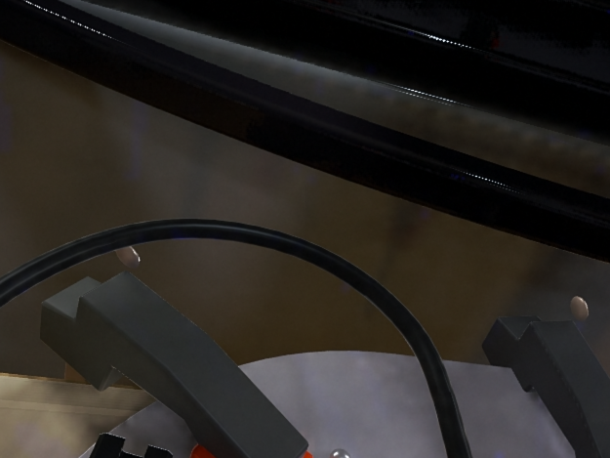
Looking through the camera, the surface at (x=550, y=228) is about 0.31 m away.
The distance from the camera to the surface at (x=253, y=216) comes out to 0.40 m.
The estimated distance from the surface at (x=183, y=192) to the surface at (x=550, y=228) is 0.19 m.
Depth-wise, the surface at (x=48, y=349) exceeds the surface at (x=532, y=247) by 0.09 m.
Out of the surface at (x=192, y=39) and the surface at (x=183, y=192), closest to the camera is the surface at (x=192, y=39).
